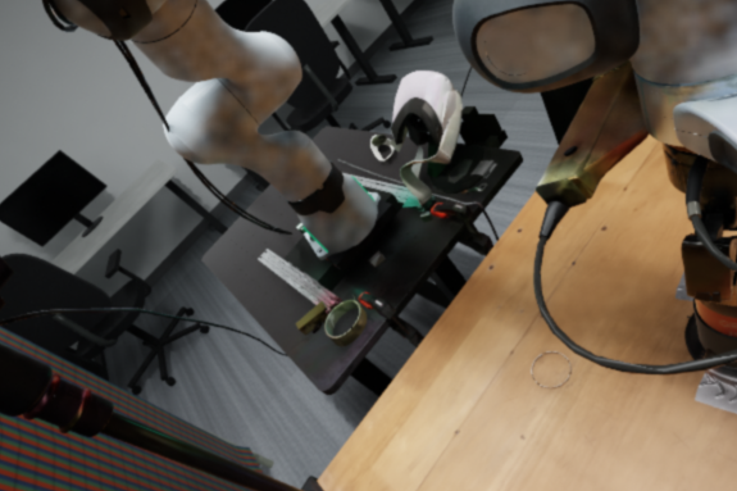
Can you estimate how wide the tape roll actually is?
About 3.1 inches
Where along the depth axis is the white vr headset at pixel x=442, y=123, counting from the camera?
About 33.0 inches
